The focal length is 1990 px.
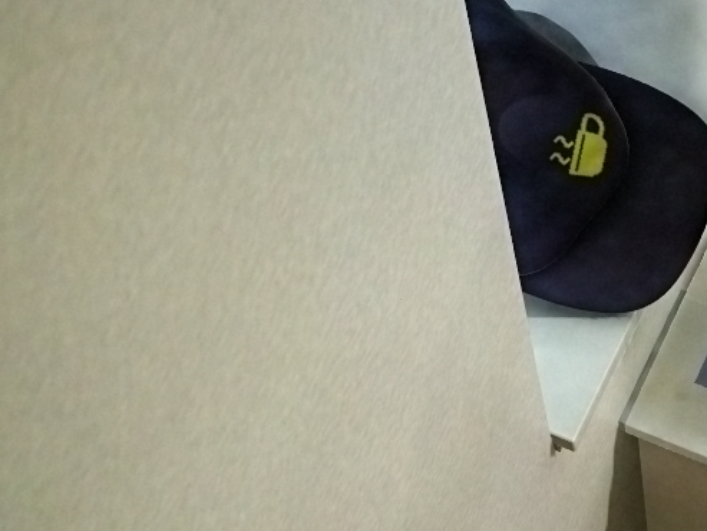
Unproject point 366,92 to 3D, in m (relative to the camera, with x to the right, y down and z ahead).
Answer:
(0.005, -0.067, 0.768)

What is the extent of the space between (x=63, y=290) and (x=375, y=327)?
0.285 metres

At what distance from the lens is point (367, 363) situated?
2.894 feet

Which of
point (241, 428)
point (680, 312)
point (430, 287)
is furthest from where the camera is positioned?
point (680, 312)

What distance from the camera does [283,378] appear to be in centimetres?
79.5

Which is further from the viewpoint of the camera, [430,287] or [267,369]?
[430,287]

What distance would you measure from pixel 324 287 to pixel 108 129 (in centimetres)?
22.1

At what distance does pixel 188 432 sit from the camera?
2.392 feet

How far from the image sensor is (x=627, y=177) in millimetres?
1251

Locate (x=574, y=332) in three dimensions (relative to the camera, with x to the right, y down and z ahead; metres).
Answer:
(0.143, 0.043, 1.279)

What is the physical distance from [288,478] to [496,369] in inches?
10.28

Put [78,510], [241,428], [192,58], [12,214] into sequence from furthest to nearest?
1. [241,428]
2. [78,510]
3. [192,58]
4. [12,214]

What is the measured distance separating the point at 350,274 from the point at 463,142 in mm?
105

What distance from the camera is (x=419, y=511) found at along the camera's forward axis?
40.95 inches

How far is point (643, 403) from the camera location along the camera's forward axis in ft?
4.688

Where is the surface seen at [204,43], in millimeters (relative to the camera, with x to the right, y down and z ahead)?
(-47, -70, 631)

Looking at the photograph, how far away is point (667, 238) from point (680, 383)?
8.49 inches

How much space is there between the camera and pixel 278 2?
669 millimetres

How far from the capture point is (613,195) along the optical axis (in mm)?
1250

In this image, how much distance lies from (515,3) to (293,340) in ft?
2.177

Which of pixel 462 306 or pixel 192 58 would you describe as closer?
pixel 192 58

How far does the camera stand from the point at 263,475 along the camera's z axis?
81.4 centimetres

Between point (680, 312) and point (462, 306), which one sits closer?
point (462, 306)
